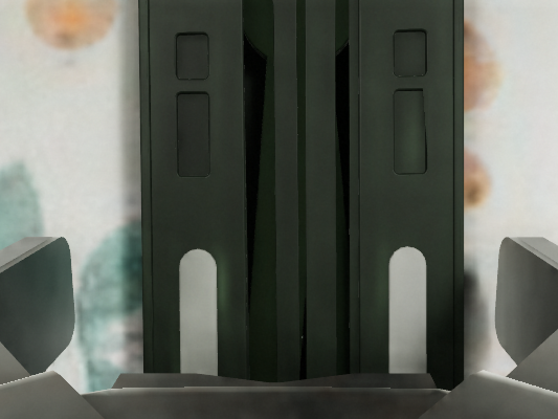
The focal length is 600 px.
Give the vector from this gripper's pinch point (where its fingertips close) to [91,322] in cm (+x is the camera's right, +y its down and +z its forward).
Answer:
(-4.4, 1.1, 1.0)

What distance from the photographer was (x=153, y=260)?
0.118 m

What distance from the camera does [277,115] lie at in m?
0.117

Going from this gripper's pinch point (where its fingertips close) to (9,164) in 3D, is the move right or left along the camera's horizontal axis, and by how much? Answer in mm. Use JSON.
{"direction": "left", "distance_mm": 62}

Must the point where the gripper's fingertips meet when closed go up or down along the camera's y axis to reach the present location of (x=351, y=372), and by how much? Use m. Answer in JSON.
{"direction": "down", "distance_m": 0.018}

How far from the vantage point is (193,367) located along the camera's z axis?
4.62 inches

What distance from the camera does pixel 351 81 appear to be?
11.7 cm

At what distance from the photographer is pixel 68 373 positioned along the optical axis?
0.447 ft

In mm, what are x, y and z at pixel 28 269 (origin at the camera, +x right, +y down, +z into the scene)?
(-42, 10, 101)

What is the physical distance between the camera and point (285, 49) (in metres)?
0.117

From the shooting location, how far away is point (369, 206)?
11.6 centimetres

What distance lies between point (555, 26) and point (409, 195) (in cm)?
5.3

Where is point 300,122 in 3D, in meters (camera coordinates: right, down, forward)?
(0.004, -0.017, 0.118)

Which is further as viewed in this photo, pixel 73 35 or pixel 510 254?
pixel 73 35

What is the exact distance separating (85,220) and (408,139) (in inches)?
2.88

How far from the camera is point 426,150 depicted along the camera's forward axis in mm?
116

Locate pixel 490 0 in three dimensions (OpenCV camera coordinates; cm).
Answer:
(4.6, -4.6, 13.0)

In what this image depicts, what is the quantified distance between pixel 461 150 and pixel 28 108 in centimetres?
9.4

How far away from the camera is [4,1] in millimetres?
135

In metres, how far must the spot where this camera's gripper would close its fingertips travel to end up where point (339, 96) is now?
0.040

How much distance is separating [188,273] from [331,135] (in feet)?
0.128

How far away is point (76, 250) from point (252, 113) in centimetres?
5.0

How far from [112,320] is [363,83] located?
0.249 ft
